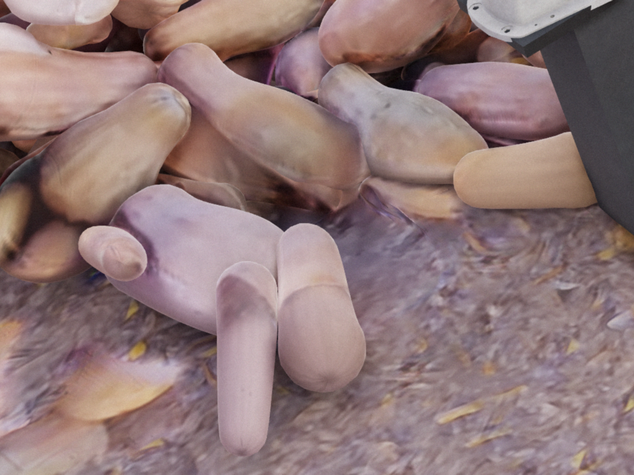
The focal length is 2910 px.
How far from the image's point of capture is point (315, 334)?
362.1cm

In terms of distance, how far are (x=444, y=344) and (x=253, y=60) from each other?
693 mm

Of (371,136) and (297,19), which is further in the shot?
(297,19)

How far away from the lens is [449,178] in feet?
12.664

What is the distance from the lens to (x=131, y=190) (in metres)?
3.983

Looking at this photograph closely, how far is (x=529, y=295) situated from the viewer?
371.1 centimetres

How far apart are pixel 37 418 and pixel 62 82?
471 millimetres

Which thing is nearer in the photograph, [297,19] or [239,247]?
[239,247]

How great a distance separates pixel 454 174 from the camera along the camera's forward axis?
12.553 feet

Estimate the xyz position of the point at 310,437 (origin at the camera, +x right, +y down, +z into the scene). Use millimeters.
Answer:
(-8, 251, 3655)

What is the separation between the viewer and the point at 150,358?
3892 mm

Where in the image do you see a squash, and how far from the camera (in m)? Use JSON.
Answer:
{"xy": [416, 128], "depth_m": 3.871}

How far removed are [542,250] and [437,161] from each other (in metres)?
0.197

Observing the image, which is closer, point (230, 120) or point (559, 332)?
point (559, 332)

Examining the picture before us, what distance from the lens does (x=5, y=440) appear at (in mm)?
3885

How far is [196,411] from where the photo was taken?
3775 millimetres

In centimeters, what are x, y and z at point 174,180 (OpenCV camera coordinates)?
(-19.8, -8.0, 403.5)

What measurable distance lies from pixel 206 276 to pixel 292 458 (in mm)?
293
